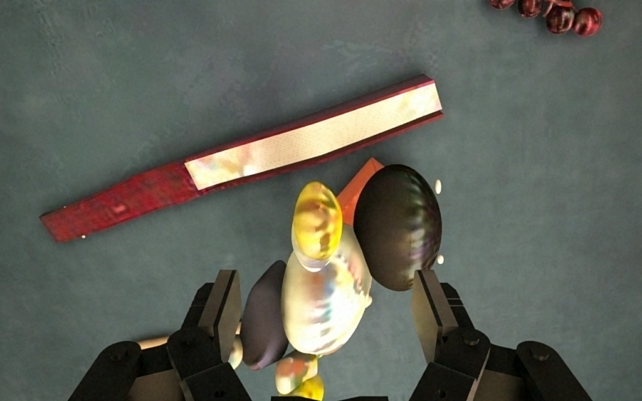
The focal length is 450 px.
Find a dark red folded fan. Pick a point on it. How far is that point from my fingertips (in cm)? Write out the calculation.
Where the fingertips would meet: pixel (326, 288), depth ~ 18.4 cm
Dark red folded fan: pixel (203, 170), depth ~ 34.6 cm
Forward = object depth - fingertip depth = 34.6 - 18.4 = 16.2 cm
Right of the fingertips ~ -9.2 cm
Down from the fingertips ~ -5.8 cm
Distance = sqrt(forward**2 + right**2 + down**2) = sqrt(16.2**2 + (-9.2)**2 + (-5.8)**2) = 19.5 cm
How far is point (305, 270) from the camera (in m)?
0.237
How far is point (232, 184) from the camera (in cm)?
34.8
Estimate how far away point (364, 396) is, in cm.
12.0
